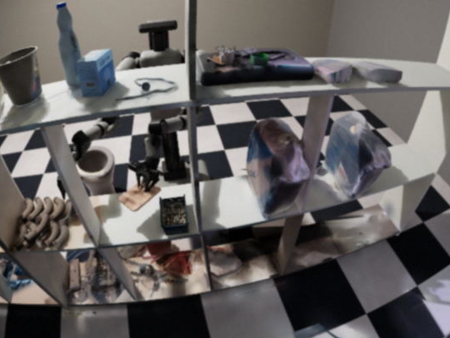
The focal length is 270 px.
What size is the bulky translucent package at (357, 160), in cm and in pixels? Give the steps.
True size ~ 32.8 cm
Endpoints: (331, 126), (374, 182)
Apparent size = sqrt((374 - 331)**2 + (182 - 126)**2) = 71 px
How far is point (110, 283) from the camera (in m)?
1.24
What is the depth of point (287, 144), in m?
1.00
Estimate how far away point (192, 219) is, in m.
1.05
